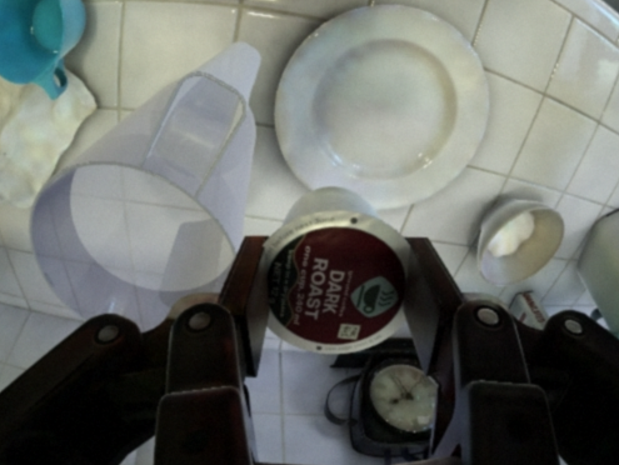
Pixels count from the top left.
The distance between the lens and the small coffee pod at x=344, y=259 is 99 millimeters.
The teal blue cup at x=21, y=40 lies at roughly 239 millimeters from the camera.
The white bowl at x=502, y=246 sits 434 millimeters from the camera.
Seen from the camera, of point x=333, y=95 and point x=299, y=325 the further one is point x=333, y=95.
